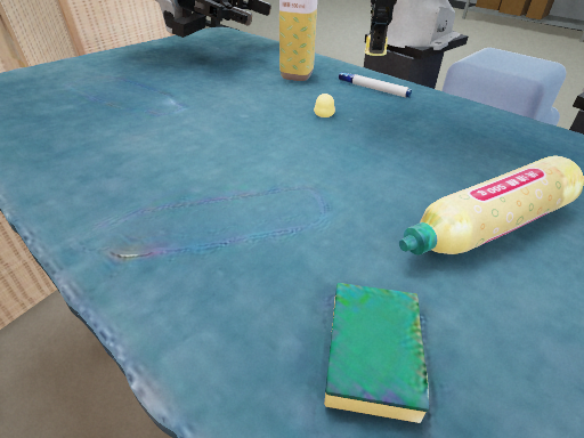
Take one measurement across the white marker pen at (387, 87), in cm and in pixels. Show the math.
True span ≈ 11.8 cm
Endpoints: (352, 78), (411, 93)
Apparent span = √((411 − 352)² + (93 − 78)²) = 61 px
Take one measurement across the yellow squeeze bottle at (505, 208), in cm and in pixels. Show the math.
True span ≈ 5.8 cm
Endpoints: (494, 177), (514, 229)
Apparent span = √((514 − 494)² + (229 − 177)²) = 56 px
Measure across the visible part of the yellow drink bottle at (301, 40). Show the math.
True span ≈ 6.6 cm
Endpoints: (279, 40), (314, 40)
Apparent span = 314 − 279 = 35 px
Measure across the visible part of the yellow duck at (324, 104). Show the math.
True span ≈ 3.8 cm
Endpoints: (324, 93), (324, 117)
Apparent span = 117 − 93 = 24 px
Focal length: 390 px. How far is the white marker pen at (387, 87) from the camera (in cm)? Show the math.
Distance = focal length × true span ÷ apparent span = 390 × 11.8 ÷ 61 = 75.4 cm
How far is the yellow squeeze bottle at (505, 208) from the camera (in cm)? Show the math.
Distance = focal length × true span ÷ apparent span = 390 × 5.8 ÷ 56 = 40.4 cm
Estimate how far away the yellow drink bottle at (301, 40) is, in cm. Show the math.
Distance = focal length × true span ÷ apparent span = 390 × 6.6 ÷ 35 = 73.5 cm
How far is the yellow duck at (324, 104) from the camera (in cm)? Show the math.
Distance = focal length × true span ÷ apparent span = 390 × 3.8 ÷ 24 = 61.8 cm
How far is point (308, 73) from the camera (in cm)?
76.3
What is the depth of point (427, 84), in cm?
100.8
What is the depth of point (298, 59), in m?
0.740
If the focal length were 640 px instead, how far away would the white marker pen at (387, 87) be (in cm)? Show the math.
Distance = focal length × true span ÷ apparent span = 640 × 11.8 ÷ 61 = 123.8 cm
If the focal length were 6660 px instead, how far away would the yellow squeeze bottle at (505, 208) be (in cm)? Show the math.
Distance = focal length × true span ÷ apparent span = 6660 × 5.8 ÷ 56 = 689.8 cm
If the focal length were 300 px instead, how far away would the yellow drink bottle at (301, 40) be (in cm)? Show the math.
Distance = focal length × true span ÷ apparent span = 300 × 6.6 ÷ 35 = 56.6 cm
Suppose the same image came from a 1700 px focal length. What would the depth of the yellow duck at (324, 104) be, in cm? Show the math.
Distance = focal length × true span ÷ apparent span = 1700 × 3.8 ÷ 24 = 269.2 cm
